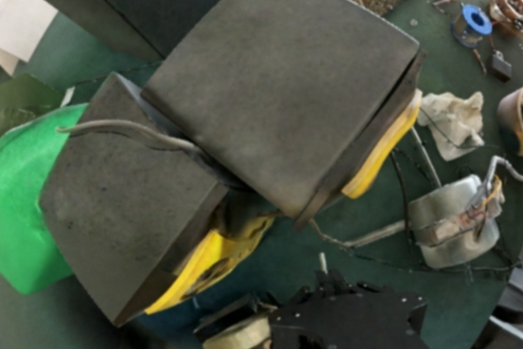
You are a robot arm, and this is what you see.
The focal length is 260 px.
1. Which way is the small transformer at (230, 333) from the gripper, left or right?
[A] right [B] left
B
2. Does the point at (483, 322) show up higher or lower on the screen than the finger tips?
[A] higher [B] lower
B
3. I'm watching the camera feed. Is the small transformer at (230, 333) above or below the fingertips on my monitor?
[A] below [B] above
A
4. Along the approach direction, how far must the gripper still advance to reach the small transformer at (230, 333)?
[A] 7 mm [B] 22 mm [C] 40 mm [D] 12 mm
C
